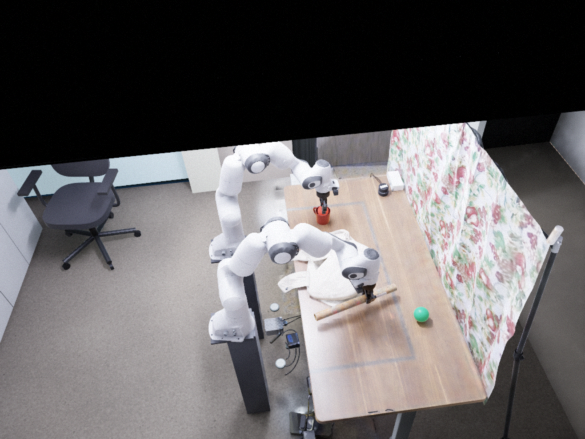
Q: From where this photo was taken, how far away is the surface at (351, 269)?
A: 6.9 ft, roughly.
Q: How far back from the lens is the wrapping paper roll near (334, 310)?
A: 7.5 ft, roughly.
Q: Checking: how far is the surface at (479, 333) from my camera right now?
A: 6.9 ft, roughly.
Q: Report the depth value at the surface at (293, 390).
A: About 9.9 ft.
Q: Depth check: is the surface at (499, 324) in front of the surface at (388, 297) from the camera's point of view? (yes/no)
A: yes
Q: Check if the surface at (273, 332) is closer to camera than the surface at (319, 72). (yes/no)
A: no
